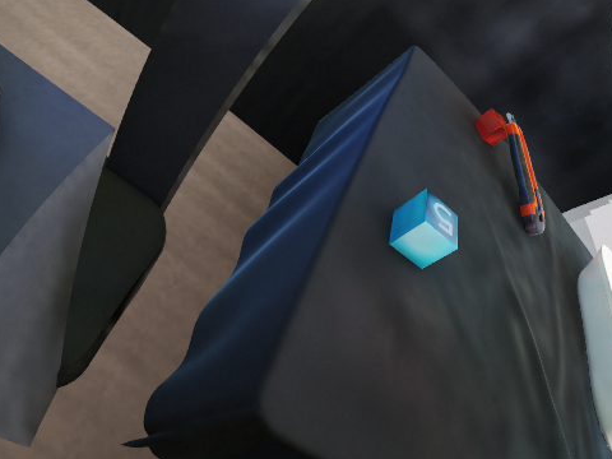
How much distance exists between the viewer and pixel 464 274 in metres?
0.28

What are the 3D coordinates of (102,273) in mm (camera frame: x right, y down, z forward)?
(-347, 69, 638)

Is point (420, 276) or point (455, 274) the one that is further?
point (455, 274)

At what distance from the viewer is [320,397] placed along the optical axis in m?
0.16

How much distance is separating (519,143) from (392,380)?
357 mm

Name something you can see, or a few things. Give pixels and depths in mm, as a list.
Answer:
- utility knife [532, 196]: 403 mm
- red block [487, 125]: 459 mm
- white basket [602, 301]: 373 mm
- cyan block [435, 226]: 226 mm

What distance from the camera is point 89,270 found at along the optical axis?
62.6cm

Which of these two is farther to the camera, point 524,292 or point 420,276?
point 524,292

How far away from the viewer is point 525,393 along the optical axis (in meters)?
0.26

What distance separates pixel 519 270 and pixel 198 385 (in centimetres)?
29.9

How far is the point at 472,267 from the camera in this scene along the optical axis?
29.3 cm

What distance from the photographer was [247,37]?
1.616 feet

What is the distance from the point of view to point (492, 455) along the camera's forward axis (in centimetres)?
20.6

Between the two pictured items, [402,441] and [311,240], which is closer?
[402,441]

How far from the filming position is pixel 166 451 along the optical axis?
23.7cm

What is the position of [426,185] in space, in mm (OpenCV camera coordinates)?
(94, -35, 310)

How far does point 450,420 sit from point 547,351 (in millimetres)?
177

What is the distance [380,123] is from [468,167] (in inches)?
5.00
